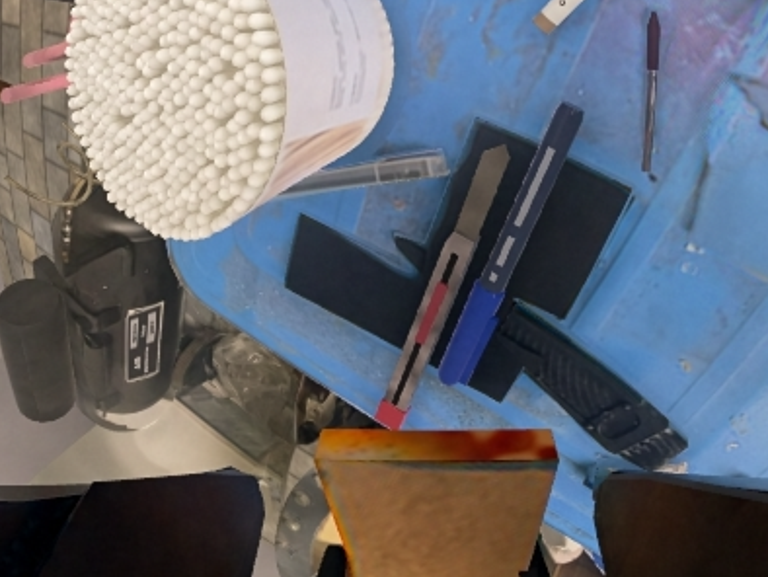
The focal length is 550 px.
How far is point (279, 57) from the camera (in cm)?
12.2
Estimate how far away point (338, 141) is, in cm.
17.4
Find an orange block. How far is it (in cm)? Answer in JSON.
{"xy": [427, 494], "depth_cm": 9.0}
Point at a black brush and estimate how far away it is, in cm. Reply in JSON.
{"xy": [618, 418], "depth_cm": 21.2}
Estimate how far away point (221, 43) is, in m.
0.122
